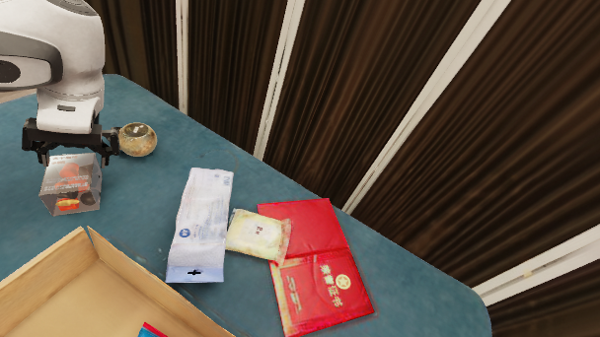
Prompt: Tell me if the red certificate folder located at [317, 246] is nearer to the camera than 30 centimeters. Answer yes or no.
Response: No

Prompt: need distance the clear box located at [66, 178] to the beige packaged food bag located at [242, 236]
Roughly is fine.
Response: About 39 centimeters.

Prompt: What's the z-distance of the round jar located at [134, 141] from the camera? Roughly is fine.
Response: Roughly 66 centimeters from the viewpoint.

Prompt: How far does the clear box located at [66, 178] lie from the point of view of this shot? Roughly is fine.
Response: Depth: 54 centimeters.

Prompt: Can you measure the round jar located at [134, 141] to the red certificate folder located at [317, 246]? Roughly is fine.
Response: Just about 54 centimeters.

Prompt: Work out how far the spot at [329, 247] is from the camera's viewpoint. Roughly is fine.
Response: It's roughly 68 centimeters from the lens.

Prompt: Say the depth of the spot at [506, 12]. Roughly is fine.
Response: It's 64 centimeters away.

